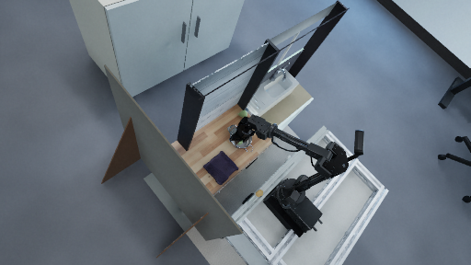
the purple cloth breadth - 4.1 inches
